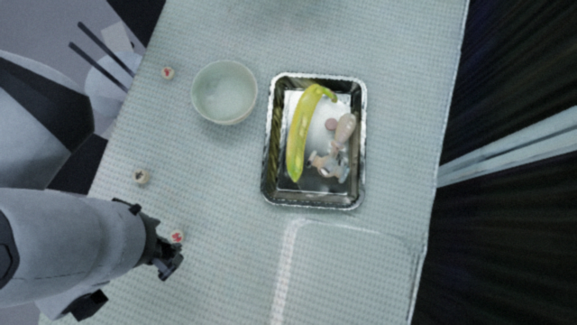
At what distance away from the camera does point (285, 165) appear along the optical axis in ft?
1.985

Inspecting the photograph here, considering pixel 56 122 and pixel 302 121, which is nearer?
pixel 56 122

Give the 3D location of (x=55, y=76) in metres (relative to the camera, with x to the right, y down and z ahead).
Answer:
(-0.203, -0.075, 0.278)

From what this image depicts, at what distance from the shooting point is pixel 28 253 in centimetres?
20.9

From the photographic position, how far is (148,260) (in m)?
0.409

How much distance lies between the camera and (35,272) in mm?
216

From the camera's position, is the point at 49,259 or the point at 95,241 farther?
the point at 95,241

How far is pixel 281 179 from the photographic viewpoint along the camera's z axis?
0.600 meters

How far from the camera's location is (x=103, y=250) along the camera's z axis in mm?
287

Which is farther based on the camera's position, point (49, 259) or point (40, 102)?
point (40, 102)

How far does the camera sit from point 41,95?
0.257 meters

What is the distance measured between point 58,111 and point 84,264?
0.129 m

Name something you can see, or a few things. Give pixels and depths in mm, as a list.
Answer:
- yellow banana (295, 166): 573 mm
- toy hammer (343, 126): 584 mm

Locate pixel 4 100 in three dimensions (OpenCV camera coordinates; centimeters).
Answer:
(-21.9, -4.8, 24.6)

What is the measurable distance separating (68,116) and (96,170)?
56.8 cm

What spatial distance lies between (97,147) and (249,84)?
0.417m

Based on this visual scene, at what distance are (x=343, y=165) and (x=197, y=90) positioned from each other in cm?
30.5

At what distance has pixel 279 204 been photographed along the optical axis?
571mm
